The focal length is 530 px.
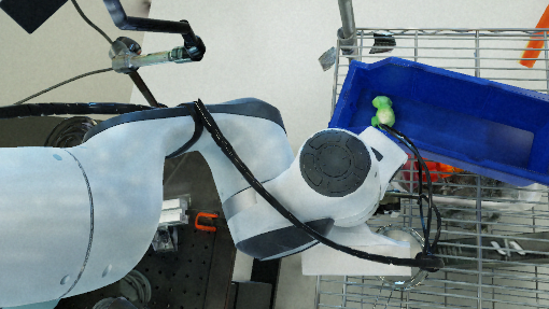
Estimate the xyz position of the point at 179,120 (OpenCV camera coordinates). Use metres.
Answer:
(-0.092, -0.034, 0.510)

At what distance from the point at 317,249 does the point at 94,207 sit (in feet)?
1.20

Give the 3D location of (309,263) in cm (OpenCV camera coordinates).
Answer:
(4.3, 13.3, 68.2)

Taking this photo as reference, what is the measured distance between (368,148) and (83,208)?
0.29 meters

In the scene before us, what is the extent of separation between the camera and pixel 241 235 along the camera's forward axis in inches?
22.29

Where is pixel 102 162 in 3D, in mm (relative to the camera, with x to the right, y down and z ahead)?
(-128, 5, 398)

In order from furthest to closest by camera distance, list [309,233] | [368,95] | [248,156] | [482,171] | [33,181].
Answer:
[368,95], [482,171], [248,156], [309,233], [33,181]

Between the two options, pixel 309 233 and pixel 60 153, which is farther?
pixel 309 233

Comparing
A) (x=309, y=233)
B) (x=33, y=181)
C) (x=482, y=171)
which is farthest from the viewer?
(x=482, y=171)

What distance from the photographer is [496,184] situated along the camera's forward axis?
142.8cm

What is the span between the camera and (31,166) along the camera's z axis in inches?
13.86

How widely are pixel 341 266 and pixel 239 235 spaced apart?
0.17m

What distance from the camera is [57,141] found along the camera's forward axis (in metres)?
1.04

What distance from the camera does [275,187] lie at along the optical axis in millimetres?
548

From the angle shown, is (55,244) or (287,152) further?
(287,152)

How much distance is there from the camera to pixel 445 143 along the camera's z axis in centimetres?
94.3

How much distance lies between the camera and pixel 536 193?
1.32m

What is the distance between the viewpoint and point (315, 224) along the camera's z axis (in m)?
0.56

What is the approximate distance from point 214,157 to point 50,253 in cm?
26.6

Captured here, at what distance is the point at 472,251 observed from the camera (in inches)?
52.62

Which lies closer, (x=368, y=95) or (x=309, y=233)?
(x=309, y=233)

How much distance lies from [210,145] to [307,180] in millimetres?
126
